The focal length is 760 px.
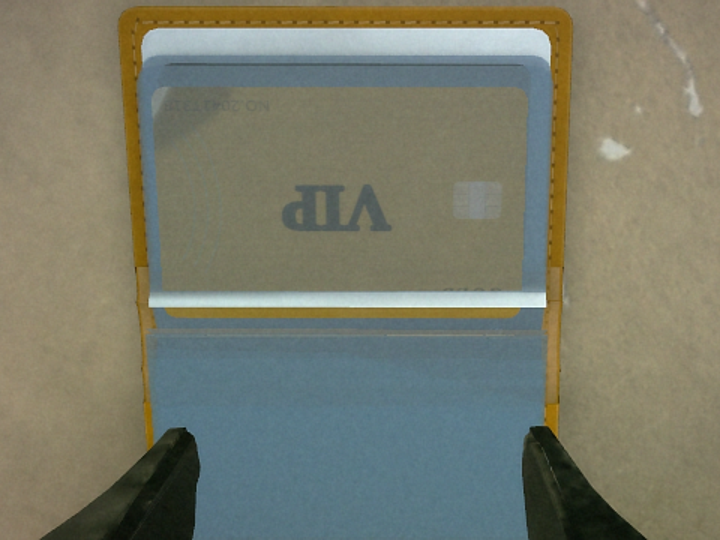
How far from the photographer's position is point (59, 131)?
18.6 cm

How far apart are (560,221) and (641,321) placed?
0.112 ft

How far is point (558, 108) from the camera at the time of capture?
17.5 cm

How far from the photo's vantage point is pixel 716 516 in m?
0.195

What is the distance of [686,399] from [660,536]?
0.127ft

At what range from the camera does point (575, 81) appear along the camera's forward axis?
0.579 feet

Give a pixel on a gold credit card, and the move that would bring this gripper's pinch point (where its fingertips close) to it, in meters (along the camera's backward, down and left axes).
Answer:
(387,314), offset (-0.020, -0.036, -0.007)

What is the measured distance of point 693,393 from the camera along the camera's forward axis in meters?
0.189

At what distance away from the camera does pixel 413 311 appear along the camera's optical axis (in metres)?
0.181

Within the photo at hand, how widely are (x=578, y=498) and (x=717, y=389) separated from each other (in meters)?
0.083

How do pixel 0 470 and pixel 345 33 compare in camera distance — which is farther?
pixel 0 470

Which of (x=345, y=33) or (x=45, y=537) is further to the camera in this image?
(x=345, y=33)

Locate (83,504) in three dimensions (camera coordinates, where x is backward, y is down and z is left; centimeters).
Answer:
(-20.5, 6.2, 7.3)

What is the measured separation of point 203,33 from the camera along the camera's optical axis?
176 mm

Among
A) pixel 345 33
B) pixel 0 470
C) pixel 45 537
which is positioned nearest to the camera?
pixel 45 537

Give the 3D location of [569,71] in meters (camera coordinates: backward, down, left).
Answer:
(-0.173, -0.046, -0.049)

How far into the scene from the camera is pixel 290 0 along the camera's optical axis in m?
0.177
